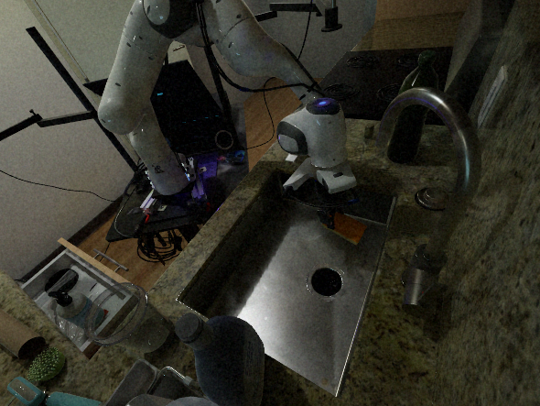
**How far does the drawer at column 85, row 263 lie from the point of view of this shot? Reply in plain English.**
The depth is 79.3 cm.

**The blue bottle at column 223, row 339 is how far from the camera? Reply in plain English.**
Approximately 28.7 cm.

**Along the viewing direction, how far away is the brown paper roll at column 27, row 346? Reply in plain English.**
The depth is 54.0 cm.

